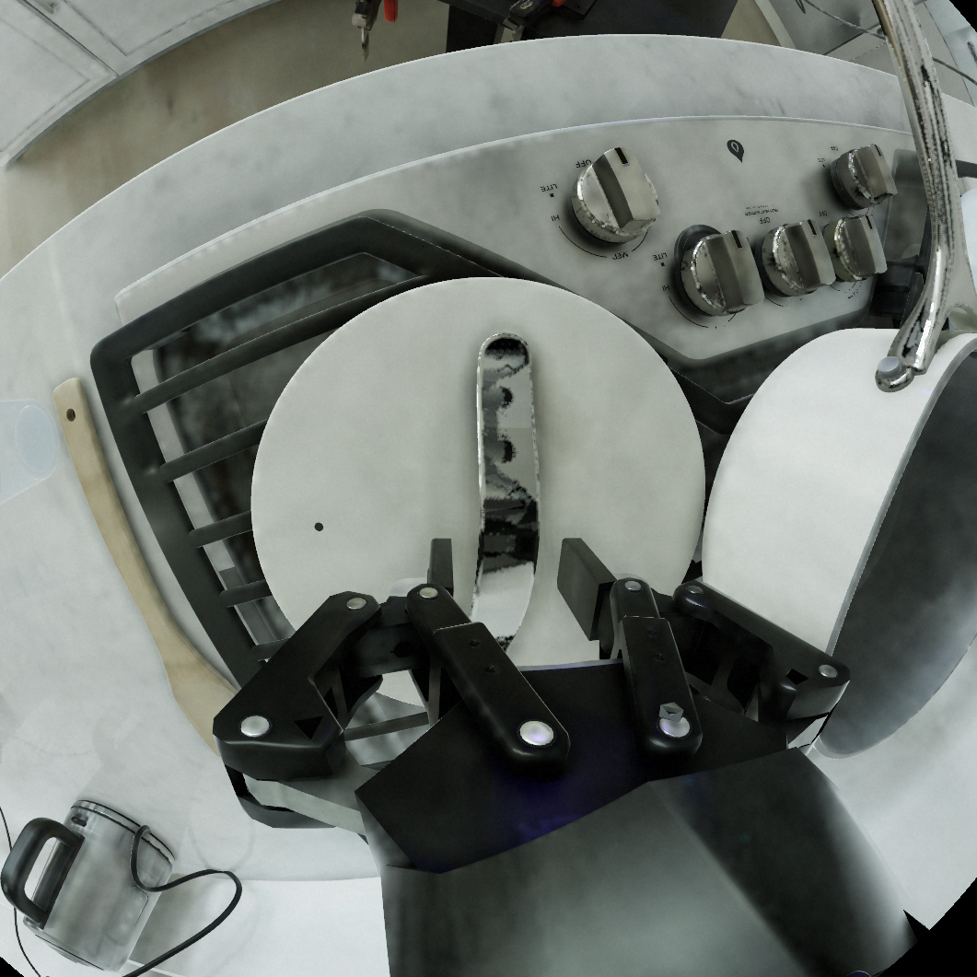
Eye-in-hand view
left/right distance from the fingertips to the wooden spatula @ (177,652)
(in cm) Digits only. Positive means right.
-20.2

Does the white pot @ (917,511) lie closer than 20 cm to the tips of the claw? Answer yes or no.
no

Should the hand be moved left or right to match up with the clear plastic cup @ (20,455)?
left

Left or right of the claw is the spot at (827,306)?
right

Distance, please: fingertips to the cast iron grate @ (184,542). (in cm) Digits only.
15.4

